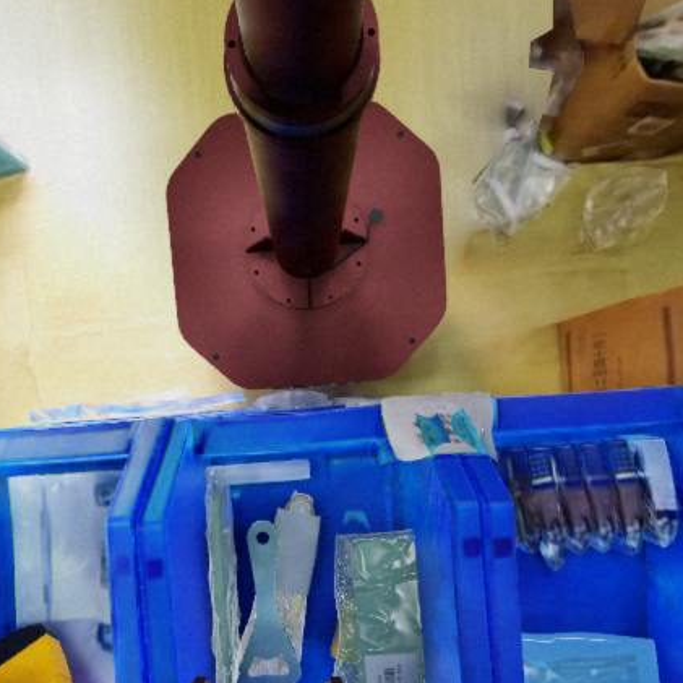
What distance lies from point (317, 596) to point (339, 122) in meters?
0.407

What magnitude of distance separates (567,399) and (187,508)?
0.175 m

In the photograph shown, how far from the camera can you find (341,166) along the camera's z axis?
526 millimetres

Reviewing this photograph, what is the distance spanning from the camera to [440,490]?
5.82 inches

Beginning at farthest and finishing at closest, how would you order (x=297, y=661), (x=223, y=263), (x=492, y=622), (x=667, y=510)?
(x=223, y=263)
(x=667, y=510)
(x=297, y=661)
(x=492, y=622)

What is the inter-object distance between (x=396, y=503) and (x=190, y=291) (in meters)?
0.773

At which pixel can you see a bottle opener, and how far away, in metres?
(271, 630), 0.178 metres

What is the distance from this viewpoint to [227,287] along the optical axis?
2.878ft

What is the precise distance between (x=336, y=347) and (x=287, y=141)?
49.1 cm

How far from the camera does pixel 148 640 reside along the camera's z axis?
119mm

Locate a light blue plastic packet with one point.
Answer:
[615,677]

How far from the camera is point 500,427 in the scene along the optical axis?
0.631ft

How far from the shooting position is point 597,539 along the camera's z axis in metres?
0.200

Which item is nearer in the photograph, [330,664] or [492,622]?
[492,622]

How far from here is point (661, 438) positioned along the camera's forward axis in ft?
0.680

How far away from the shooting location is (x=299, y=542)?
189 millimetres

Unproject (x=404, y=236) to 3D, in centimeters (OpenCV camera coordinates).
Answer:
(11.0, -18.9, 92.7)

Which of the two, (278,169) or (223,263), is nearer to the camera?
(278,169)

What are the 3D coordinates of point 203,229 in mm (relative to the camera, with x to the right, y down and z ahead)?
(-302, -211, 892)
